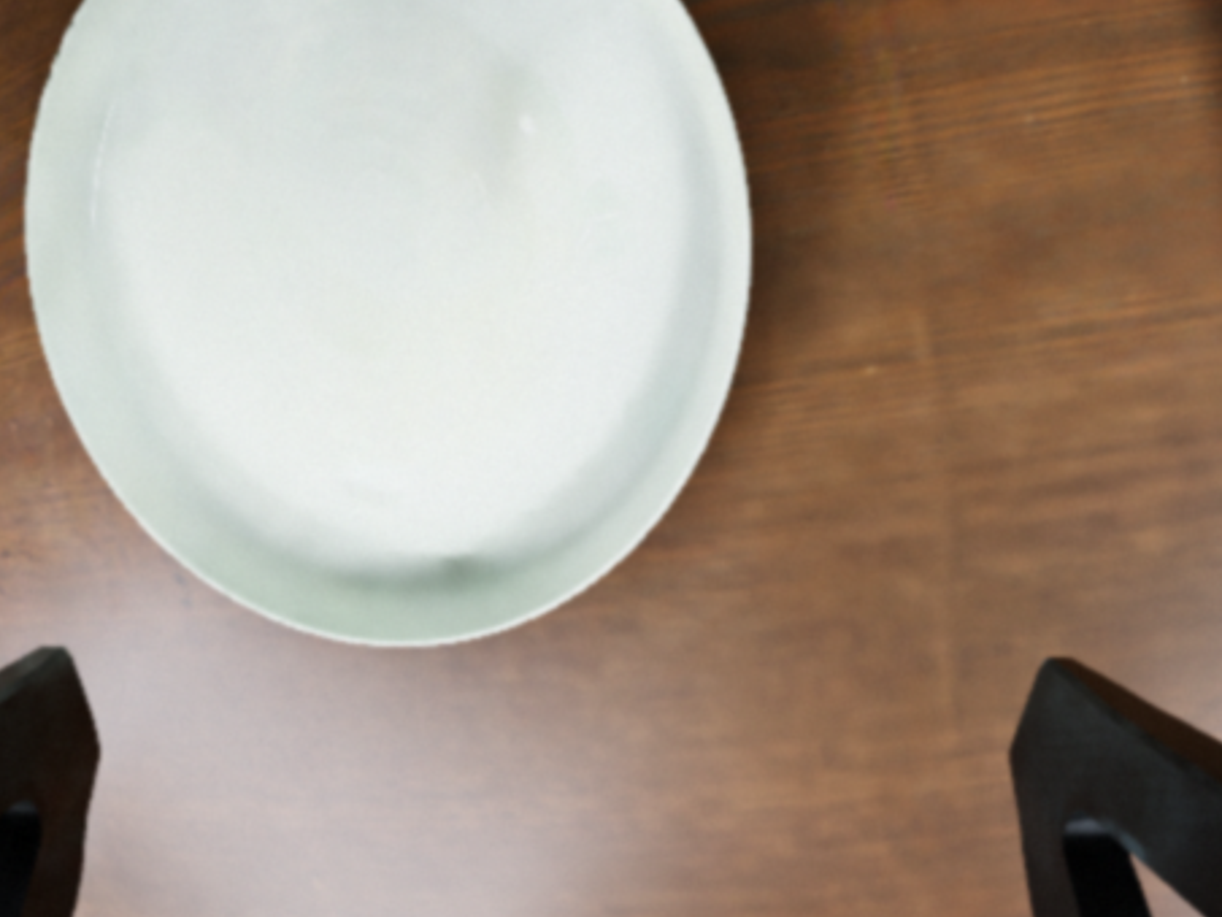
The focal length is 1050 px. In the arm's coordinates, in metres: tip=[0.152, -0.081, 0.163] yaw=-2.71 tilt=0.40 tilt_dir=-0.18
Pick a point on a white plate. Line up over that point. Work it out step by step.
White plate: pixel (385, 90)
Where the gripper would land: (764, 405)
Error right in the image ≈ -0.086 m
Error up in the image ≈ 0.067 m
Image right, in the arm's axes = (cos(yaw), sin(yaw)) = (cos(-2.71), sin(-2.71)) = (-0.908, -0.418)
Image up, in the arm's axes = (-sin(yaw), cos(yaw)) = (0.418, -0.908)
Move = error right · image right + error up · image up = -0.086 · (-0.908, -0.418) + 0.067 · (0.418, -0.908) = (0.106, -0.025) m
New position = tip + move = (0.152, -0.081) + (0.106, -0.025) = (0.258, -0.106) m
Length of the move = √(0.106² + (-0.025)²) = 0.109 m
Lined up to begin with (within 0.02 m)? 0.109 ≥ 0.02, so no
